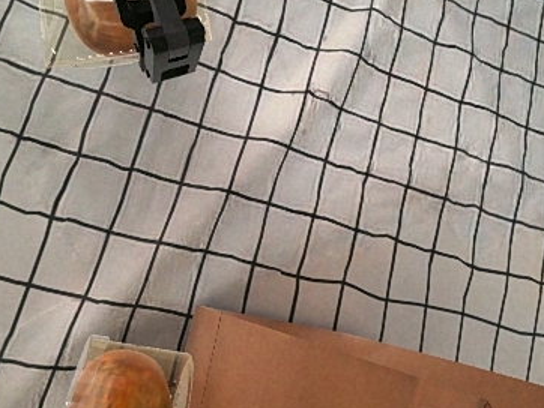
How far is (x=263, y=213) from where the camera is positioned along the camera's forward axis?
362mm

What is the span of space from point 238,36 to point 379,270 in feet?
0.75

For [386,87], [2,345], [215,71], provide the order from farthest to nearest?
1. [386,87]
2. [215,71]
3. [2,345]

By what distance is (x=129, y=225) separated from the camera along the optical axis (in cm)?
33.9

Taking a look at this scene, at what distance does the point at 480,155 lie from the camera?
16.19 inches

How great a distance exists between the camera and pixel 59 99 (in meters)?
0.33

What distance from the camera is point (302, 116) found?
0.36m

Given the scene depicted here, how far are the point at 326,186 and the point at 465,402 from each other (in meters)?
0.27

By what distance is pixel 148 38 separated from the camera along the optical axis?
0.648 feet

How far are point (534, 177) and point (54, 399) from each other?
43.9 centimetres

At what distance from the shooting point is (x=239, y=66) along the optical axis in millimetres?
367

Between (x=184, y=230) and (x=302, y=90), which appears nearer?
(x=184, y=230)

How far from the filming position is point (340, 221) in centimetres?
37.4

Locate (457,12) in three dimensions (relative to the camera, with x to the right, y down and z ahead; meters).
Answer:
(0.180, -0.186, 0.419)

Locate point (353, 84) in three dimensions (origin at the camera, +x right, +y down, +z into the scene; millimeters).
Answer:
(71, -103, 382)

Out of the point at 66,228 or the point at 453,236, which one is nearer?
the point at 66,228

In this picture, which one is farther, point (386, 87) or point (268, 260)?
point (386, 87)

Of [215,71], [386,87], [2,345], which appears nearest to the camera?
[2,345]

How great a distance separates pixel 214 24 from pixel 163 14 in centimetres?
17.9

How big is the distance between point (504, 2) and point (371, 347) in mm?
364

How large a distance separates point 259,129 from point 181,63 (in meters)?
0.14

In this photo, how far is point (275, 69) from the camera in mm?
375

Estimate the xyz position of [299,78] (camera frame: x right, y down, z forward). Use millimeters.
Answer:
(23, -105, 373)
